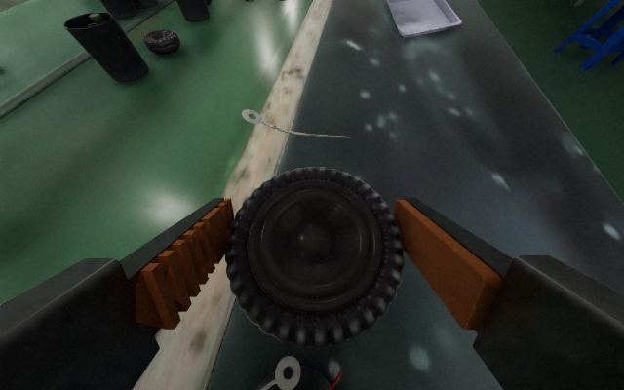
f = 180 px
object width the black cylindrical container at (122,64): 6.3 centimeters
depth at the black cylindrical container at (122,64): 29.7 centimeters
